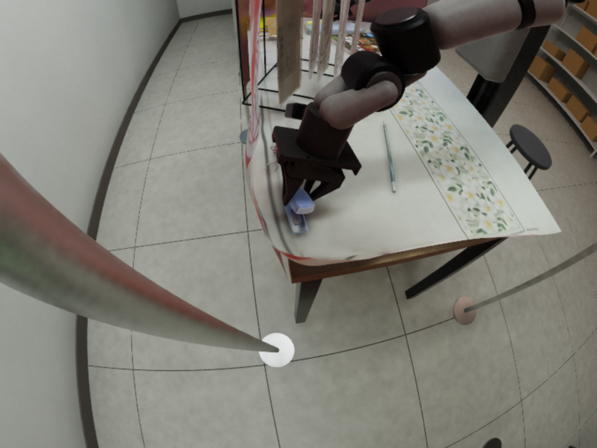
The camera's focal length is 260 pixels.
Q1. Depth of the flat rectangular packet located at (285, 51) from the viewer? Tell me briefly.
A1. 36.3 cm.

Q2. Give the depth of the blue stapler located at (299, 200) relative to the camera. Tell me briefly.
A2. Looks like 33.0 cm.

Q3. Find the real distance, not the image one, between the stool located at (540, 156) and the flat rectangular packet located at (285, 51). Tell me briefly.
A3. 142.9 cm

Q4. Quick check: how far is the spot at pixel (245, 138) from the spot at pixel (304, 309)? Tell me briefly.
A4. Around 112.5 cm, point to point.

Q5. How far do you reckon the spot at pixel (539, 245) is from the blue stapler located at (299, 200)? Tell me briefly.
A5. About 181.8 cm apart.

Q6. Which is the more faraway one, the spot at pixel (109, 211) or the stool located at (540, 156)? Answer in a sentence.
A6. That would be the spot at pixel (109, 211).

